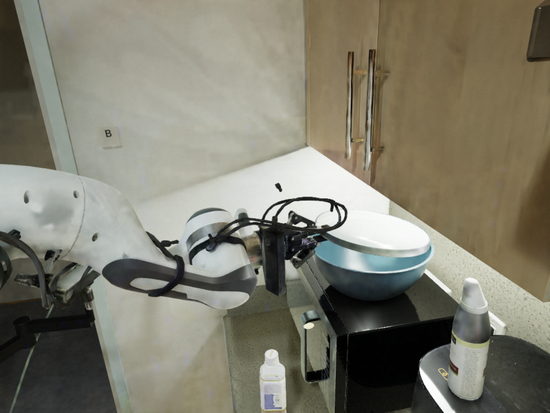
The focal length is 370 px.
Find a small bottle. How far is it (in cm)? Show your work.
Position in the image: (268, 384)
Edge pixels: (260, 387), (285, 386)
Apparent size = sqrt((285 - 260)^2 + (387 - 386)^2) = 25 px
Physical size: about 5.8 cm
Depth = focal length * physical size / apparent size = 370 * 5.8 / 25 = 85.8 cm
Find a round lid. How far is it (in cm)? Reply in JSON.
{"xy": [359, 230], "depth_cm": 84.9}
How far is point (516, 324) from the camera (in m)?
0.791
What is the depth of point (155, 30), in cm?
97.4
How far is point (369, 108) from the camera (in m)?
0.633
